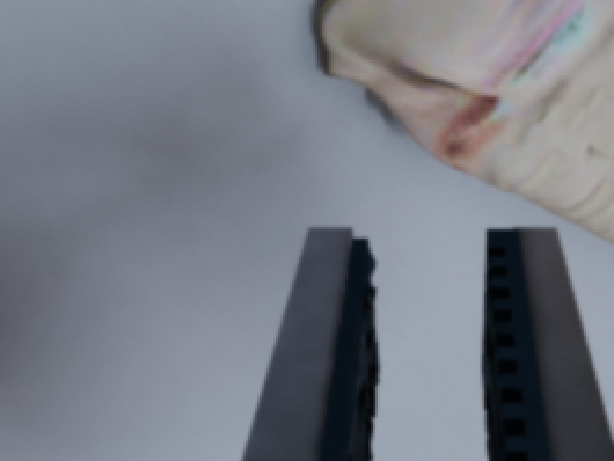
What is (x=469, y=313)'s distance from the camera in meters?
0.232

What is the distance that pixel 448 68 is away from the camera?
0.145 meters

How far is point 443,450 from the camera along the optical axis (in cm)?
25.7

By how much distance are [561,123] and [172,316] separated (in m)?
0.090

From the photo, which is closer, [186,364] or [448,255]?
[186,364]

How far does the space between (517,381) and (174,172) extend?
0.097m

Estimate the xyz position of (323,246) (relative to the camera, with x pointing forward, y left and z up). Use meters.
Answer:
(0.106, -0.002, -0.002)

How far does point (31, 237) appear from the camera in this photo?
0.517ft

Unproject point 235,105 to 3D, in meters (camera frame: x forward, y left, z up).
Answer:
(0.164, 0.013, 0.024)

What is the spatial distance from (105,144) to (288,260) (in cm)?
5.1

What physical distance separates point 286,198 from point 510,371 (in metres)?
0.100

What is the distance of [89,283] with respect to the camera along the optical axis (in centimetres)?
16.8

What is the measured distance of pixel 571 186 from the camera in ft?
0.601

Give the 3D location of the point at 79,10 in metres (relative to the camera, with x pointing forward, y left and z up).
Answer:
(0.142, 0.036, 0.036)

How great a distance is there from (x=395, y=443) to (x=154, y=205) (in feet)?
0.373

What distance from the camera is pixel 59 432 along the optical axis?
7.15 inches

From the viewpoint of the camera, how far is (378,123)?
0.184m

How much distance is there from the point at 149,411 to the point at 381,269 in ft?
0.198

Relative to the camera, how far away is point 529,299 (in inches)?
3.70
